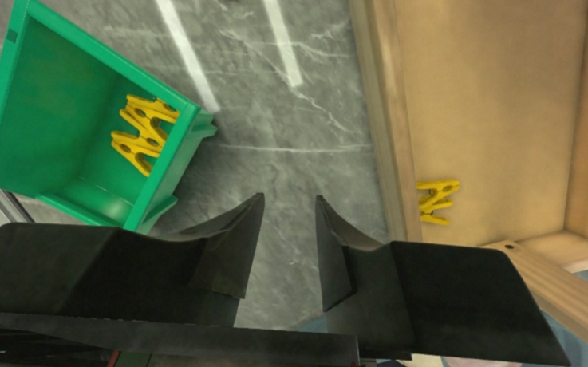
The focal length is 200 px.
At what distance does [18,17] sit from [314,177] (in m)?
0.249

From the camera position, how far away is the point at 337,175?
245 mm

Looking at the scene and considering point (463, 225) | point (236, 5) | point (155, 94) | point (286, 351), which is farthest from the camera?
point (463, 225)

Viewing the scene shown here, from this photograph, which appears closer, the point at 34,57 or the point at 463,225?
the point at 34,57

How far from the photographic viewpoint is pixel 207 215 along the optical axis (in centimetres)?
25.8

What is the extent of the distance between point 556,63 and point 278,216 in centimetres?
34.0

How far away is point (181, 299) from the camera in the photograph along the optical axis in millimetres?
56

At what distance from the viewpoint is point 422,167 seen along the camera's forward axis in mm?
236

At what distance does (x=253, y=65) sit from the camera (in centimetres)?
20.8

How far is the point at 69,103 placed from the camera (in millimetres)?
181

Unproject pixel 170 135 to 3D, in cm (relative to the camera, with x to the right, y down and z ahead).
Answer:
(-9.0, -3.6, 15.0)

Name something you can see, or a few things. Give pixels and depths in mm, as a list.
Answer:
- yellow clip [437, 185]: 230 mm

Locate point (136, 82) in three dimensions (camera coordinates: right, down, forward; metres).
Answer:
(-0.107, -0.069, 0.139)

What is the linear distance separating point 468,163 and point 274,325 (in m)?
0.348

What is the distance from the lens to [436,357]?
242 millimetres

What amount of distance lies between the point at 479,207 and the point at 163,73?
0.397 metres

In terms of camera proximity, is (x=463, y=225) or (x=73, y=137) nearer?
(x=73, y=137)

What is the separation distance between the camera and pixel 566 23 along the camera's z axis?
0.637ft
